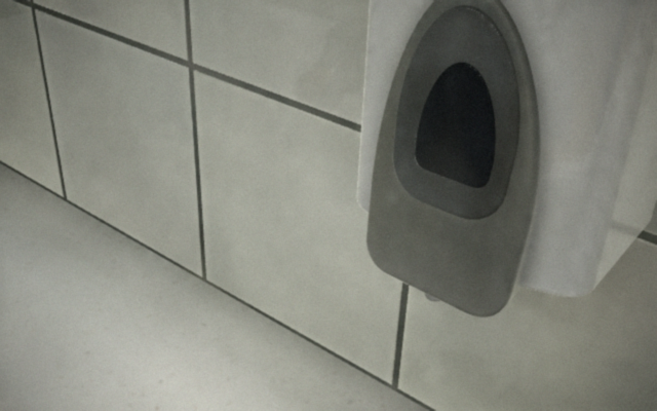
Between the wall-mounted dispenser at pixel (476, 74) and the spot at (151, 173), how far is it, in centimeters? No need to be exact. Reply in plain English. Best guess: 42 cm.
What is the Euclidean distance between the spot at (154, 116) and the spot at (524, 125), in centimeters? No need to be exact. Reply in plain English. Around 40 cm, point to point.
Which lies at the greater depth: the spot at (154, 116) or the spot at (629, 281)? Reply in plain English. the spot at (154, 116)
